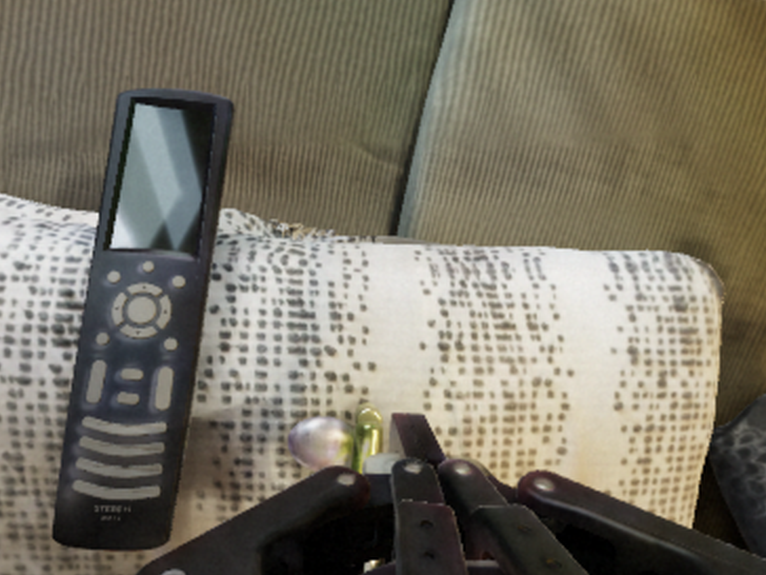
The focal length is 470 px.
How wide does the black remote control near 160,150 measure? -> roughly 5.7 cm
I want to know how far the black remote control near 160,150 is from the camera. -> roughly 24.5 cm
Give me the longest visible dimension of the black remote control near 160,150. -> roughly 23.1 cm
